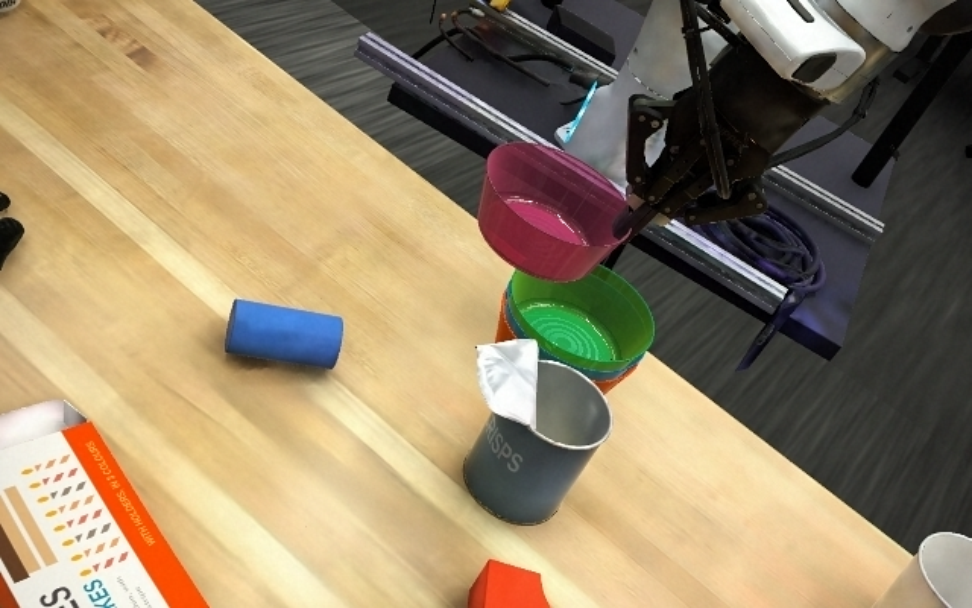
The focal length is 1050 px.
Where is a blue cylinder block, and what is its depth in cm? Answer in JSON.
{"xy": [258, 341], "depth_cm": 72.5}
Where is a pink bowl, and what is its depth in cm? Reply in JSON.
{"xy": [570, 213], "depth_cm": 83.2}
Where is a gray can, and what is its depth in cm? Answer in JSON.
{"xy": [541, 455], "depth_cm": 67.8}
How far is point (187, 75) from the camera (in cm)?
97.0
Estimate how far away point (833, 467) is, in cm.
252.7
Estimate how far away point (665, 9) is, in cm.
112.2
